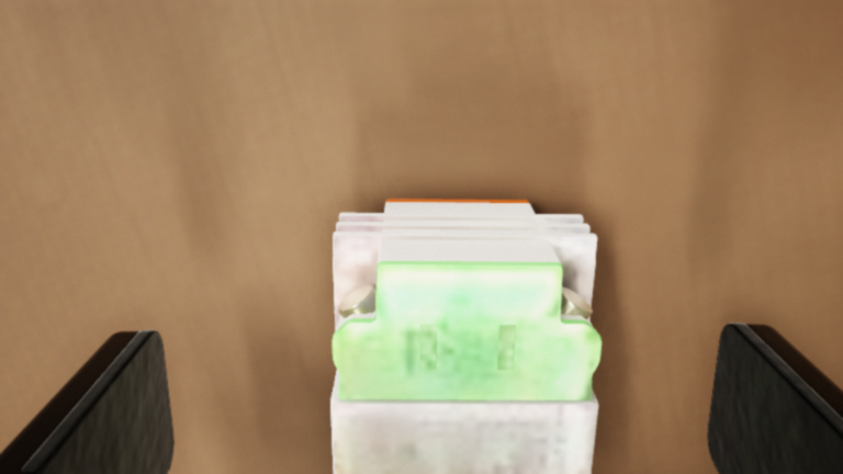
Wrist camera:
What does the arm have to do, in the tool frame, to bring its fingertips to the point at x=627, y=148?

right: 3.1 cm, then up: 3.1 cm, then forward: 1.5 cm

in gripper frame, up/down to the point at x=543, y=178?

up: 2.6 cm

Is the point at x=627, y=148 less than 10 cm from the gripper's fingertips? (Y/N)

Y

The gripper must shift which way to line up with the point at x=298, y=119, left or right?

left

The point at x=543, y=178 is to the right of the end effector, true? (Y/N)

Y

